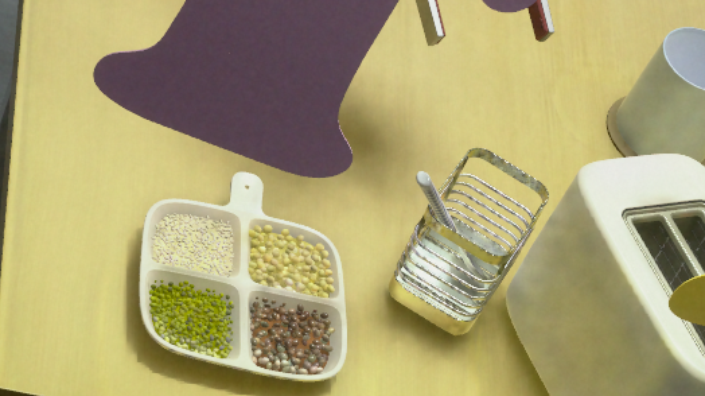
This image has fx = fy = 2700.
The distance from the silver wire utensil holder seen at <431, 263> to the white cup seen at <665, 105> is 0.32 metres.
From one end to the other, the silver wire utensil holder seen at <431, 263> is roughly 0.14 metres.
